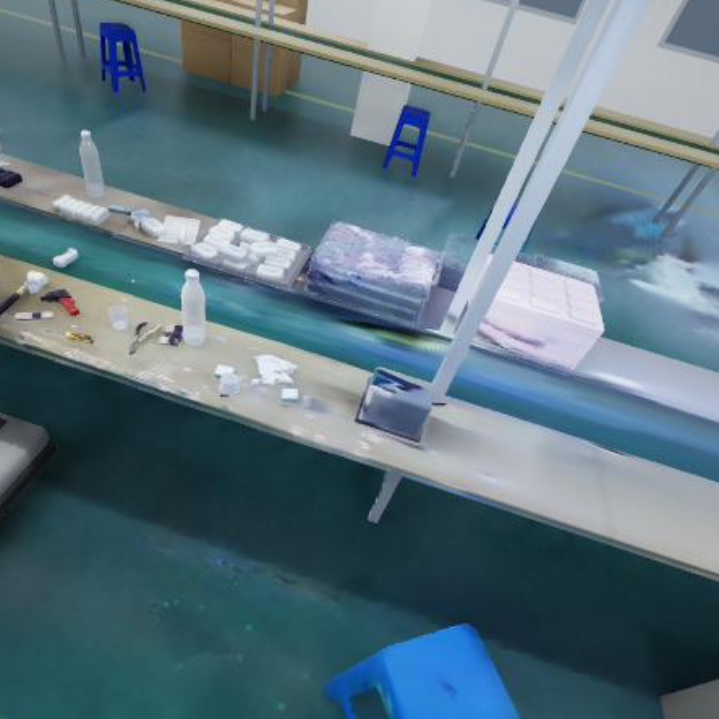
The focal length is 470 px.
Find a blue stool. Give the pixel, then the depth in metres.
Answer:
[460,695], 1.028 metres

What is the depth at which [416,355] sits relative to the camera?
156.1cm

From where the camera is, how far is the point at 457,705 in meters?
1.010

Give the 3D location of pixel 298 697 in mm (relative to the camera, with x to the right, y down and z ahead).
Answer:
(-188, 1062, 1313)

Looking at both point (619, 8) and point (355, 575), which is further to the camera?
point (355, 575)

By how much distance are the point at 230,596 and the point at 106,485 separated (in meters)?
0.666

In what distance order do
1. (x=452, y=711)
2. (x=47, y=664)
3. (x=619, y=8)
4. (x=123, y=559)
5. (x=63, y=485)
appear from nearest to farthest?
(x=619, y=8)
(x=452, y=711)
(x=47, y=664)
(x=123, y=559)
(x=63, y=485)

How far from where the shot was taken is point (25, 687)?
115.3cm

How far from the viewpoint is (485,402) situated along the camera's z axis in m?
1.463

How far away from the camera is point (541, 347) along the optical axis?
1.638m

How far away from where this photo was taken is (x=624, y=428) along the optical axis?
4.993 ft

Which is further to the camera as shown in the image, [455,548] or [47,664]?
[455,548]

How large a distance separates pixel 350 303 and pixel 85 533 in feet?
4.099

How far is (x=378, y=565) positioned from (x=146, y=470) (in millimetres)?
996

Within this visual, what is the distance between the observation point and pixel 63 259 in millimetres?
1491

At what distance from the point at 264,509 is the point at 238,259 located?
94.4 cm

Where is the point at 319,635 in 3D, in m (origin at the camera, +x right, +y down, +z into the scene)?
(-0.135, 0.949, 1.467)

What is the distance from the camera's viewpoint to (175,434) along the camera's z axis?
194.6 centimetres
